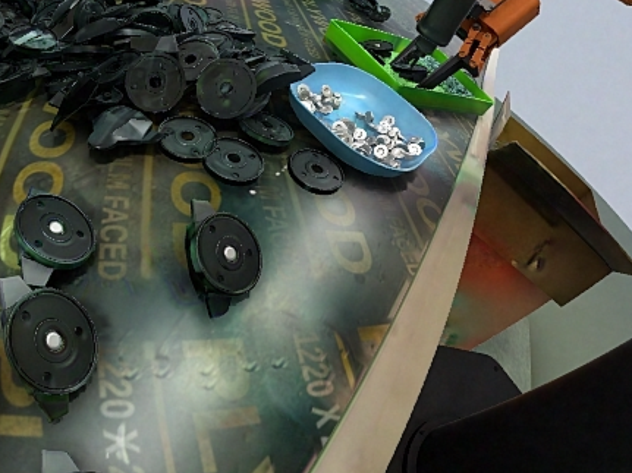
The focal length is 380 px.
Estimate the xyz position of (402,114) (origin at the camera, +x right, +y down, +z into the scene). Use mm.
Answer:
(89, -126, 370)

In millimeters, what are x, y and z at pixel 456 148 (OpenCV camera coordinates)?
(169, -106, 425)

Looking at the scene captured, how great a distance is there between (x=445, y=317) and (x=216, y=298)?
0.494ft

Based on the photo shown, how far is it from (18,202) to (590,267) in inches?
40.44

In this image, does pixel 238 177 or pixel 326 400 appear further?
pixel 238 177

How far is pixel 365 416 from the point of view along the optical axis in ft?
0.577

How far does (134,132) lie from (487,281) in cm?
97.4

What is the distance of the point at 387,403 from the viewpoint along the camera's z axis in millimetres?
185

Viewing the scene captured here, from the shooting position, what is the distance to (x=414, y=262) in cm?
26.7

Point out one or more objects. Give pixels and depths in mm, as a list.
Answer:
- open cardboard carton [556, 249]: 777 mm
- black cover [305, 155]: 281 mm

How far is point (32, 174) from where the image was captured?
17.7 cm

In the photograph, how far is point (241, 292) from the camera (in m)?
0.187

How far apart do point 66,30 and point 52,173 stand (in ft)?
0.500

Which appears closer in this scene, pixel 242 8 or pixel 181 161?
pixel 181 161

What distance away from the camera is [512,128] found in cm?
107.1

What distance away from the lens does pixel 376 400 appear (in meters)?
0.184

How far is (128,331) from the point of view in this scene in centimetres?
15.7

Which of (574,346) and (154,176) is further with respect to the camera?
(574,346)
